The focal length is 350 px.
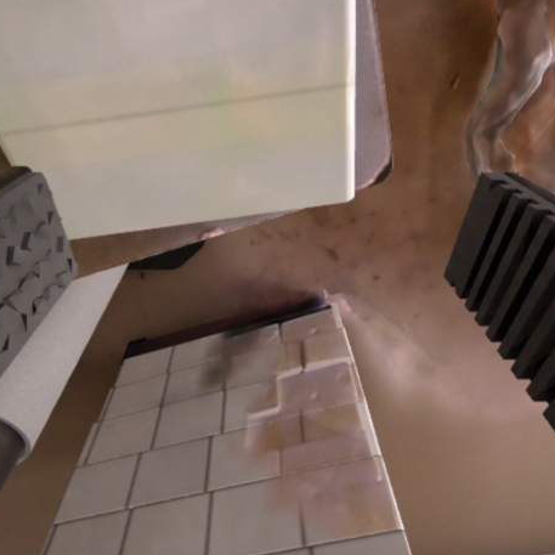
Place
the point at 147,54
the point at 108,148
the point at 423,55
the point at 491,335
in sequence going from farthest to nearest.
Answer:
the point at 423,55
the point at 108,148
the point at 147,54
the point at 491,335

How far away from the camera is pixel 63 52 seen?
0.18 m

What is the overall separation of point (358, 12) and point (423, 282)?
133.2 cm

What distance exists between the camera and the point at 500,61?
978mm

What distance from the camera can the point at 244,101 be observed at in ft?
0.66

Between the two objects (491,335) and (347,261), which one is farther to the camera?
(347,261)

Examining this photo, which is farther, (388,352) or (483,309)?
(388,352)

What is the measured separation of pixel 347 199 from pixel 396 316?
1.44 meters

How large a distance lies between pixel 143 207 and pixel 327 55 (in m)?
0.15

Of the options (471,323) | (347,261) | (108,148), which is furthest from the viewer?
(471,323)

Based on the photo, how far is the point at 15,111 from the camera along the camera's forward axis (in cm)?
19.8

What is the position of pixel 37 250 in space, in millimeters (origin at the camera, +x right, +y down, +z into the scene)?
(-42, -5, 61)

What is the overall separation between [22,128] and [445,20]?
112.4 cm

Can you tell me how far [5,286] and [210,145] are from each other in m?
0.18

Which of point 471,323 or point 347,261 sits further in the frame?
point 471,323

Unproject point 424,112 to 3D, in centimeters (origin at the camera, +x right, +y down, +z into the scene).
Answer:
(45.4, -51.2, 106.5)

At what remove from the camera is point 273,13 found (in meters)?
0.18

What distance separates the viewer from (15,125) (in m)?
0.20

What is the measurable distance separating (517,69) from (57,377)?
1.26 m

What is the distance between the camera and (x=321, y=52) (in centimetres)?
19.0

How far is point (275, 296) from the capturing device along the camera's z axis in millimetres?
1468

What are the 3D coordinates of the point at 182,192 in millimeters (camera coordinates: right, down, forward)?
(-64, -58, 233)

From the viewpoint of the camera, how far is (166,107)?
0.20 meters
